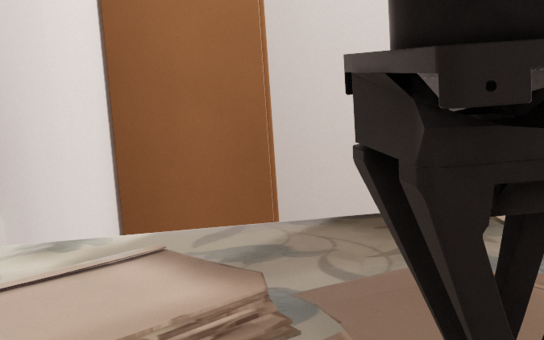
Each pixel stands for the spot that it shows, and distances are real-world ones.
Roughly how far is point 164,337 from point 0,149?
71.5 cm

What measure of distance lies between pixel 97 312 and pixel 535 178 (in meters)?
0.292

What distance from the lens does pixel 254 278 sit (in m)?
0.462

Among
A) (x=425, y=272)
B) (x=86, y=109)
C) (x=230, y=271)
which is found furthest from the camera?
(x=86, y=109)

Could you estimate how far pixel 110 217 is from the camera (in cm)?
214.6

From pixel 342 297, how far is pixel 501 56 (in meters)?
0.302

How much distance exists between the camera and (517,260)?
0.790 feet

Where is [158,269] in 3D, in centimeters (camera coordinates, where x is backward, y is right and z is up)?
(-49.9, -7.2, -6.3)

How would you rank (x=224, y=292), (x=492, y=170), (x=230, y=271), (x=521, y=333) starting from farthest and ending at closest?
(x=230, y=271)
(x=224, y=292)
(x=521, y=333)
(x=492, y=170)

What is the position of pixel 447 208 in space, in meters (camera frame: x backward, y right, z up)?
(-0.181, 0.041, -0.009)

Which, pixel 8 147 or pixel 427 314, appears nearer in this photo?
pixel 427 314

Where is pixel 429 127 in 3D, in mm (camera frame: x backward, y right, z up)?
(-178, 36, 10)

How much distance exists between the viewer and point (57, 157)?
56.36 inches

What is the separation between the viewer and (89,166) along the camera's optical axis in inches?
71.54

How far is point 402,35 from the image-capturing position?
20.5cm

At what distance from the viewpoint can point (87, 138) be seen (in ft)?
6.001

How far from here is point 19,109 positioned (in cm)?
116.0

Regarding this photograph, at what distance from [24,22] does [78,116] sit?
1.615ft

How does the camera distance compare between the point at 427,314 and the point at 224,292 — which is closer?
the point at 427,314

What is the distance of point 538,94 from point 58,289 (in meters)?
0.324

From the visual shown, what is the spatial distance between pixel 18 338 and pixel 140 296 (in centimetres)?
7.7

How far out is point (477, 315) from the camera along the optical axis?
198 millimetres

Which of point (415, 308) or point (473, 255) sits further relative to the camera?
point (415, 308)
